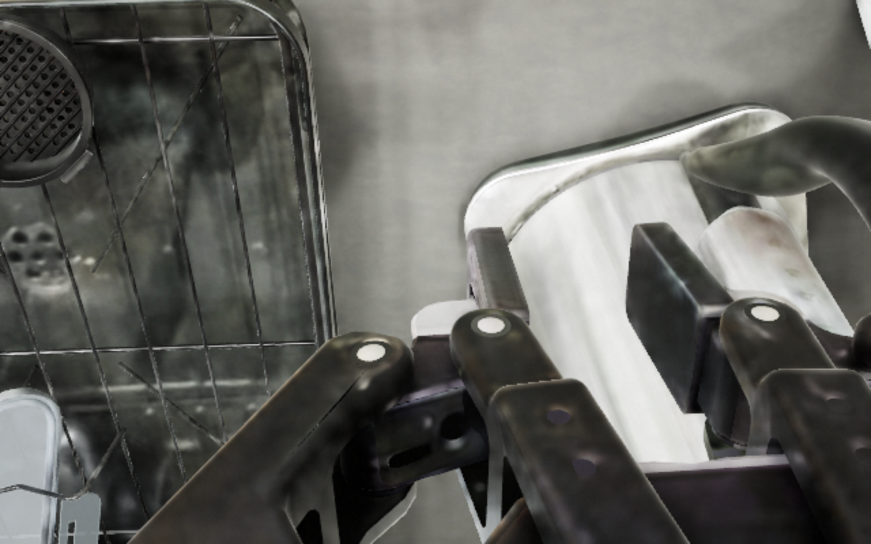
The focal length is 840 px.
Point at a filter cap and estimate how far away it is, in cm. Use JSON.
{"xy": [67, 153], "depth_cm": 33.9}
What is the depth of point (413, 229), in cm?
42.9
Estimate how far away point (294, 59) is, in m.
0.31
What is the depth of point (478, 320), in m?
0.13
